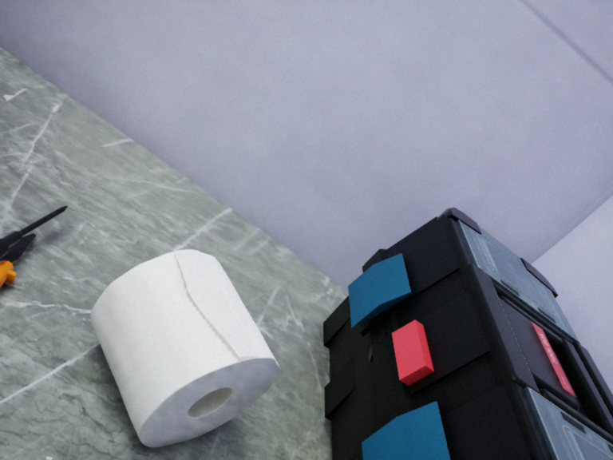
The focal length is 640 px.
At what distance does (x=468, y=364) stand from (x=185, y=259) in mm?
231

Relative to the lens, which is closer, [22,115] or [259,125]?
[22,115]

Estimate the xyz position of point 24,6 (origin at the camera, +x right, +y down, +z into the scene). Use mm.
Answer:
(-322, -254, 728)

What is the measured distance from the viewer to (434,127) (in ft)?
2.52

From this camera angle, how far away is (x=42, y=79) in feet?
2.45

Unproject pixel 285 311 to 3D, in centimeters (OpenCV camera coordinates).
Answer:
(-2.4, 9.2, 72.6)

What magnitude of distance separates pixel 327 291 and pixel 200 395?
0.40 meters

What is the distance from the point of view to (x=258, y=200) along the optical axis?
0.83 meters

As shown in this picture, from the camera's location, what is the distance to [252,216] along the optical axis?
837 millimetres

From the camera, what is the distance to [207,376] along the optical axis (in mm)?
421

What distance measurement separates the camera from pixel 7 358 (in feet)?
1.45

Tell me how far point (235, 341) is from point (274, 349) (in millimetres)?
226

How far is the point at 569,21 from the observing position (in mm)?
706

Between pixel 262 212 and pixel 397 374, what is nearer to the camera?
pixel 397 374

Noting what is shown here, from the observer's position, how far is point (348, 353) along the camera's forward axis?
66.4 centimetres

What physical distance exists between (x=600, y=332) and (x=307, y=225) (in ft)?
1.21

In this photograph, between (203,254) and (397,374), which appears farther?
(397,374)

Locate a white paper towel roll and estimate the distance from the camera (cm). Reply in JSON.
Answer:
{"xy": [175, 357], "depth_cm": 42.4}
